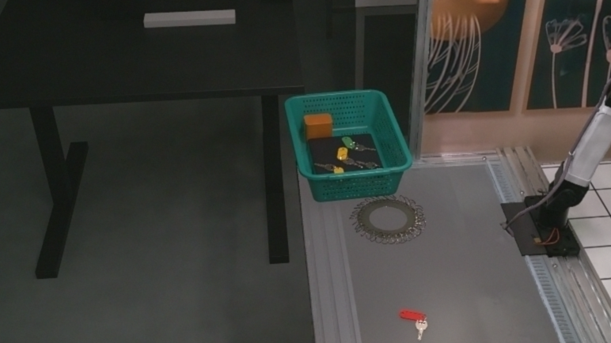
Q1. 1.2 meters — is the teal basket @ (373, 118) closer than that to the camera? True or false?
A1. False

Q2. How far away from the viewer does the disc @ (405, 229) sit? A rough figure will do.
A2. 1.8 meters

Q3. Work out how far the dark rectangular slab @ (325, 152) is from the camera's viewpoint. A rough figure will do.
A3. 2.1 meters

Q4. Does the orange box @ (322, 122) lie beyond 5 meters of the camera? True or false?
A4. False

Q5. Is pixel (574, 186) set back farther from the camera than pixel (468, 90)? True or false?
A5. False

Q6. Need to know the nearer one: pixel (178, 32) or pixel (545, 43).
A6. Pixel (545, 43)

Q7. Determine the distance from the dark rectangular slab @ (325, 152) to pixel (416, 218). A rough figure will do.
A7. 0.3 meters

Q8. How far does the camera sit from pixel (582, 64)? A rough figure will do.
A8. 2.0 meters

